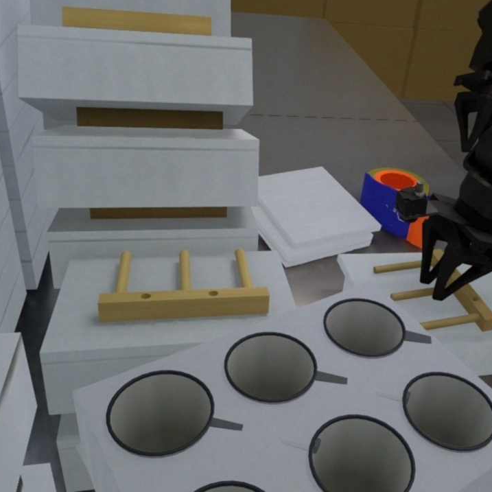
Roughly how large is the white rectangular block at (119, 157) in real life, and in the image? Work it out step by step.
Actual span ≈ 20.0 cm
Edge pixels: (32, 157), (258, 157)
Apparent span = 258 - 32 = 226 px
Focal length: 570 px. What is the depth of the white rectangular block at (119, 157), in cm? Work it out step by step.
Distance from the camera = focal length · actual span / apparent span = 570 · 20.0 / 226 = 50.4 cm
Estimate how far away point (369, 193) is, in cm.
91.5
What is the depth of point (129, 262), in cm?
51.6
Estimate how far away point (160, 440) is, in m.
0.32
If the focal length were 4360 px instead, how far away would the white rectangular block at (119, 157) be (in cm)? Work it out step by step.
Distance from the camera = focal length · actual span / apparent span = 4360 · 20.0 / 226 = 385.8 cm
